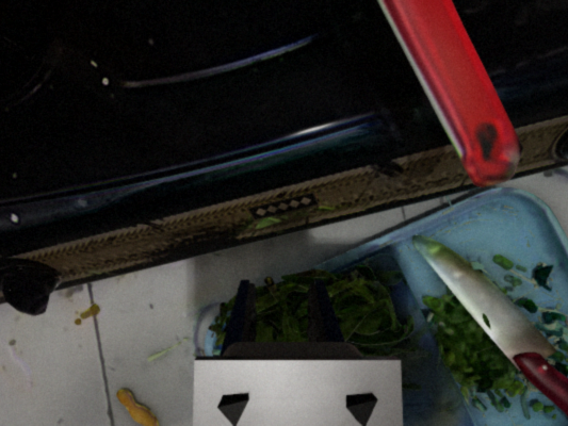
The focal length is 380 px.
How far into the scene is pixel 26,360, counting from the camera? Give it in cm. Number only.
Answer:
36.7
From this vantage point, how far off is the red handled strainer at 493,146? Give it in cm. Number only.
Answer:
15.3
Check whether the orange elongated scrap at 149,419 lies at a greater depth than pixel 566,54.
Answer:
Yes.
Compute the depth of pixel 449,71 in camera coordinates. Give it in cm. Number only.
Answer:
15.0
